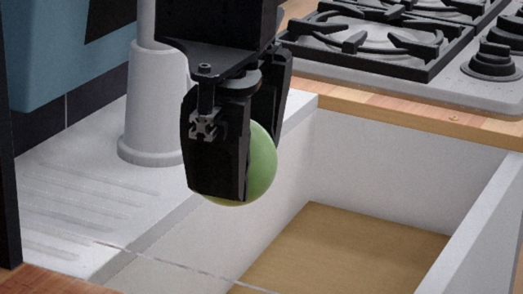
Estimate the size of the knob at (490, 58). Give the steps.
Physical size ≈ 3.3 cm
Edge pixels: (472, 55), (514, 63)
Size in the image = √((514 - 472)² + (63 - 55)²) = 43 px
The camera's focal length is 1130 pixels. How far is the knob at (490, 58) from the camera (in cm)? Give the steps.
Depth = focal length × physical size / size in the image = 1130 × 3.3 / 43 = 86.7 cm
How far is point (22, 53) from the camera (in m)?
0.635
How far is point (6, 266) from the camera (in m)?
0.581
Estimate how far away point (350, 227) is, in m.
0.848
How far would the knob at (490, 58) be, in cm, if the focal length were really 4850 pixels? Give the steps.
Depth = focal length × physical size / size in the image = 4850 × 3.3 / 43 = 372.2 cm
